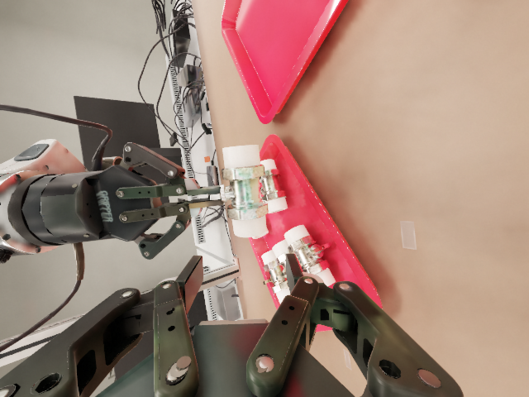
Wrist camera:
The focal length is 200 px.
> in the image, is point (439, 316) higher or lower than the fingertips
In the image, point (439, 316) appears lower than the fingertips.
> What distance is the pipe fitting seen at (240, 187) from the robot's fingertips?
8.5 centimeters in a straight line.
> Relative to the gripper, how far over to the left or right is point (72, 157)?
Estimate: 22.9 centimeters left.
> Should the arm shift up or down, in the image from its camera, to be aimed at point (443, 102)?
Looks like up.
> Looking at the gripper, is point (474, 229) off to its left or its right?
From what I can see, right.
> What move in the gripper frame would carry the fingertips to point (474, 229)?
Shift 20.5 centimeters right, 2.3 centimeters up and 1.4 centimeters forward.
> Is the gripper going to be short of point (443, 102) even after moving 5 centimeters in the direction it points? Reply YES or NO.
NO
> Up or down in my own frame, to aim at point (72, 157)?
It's up.
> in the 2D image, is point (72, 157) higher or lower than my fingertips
Point (72, 157) is higher in the 2D image.
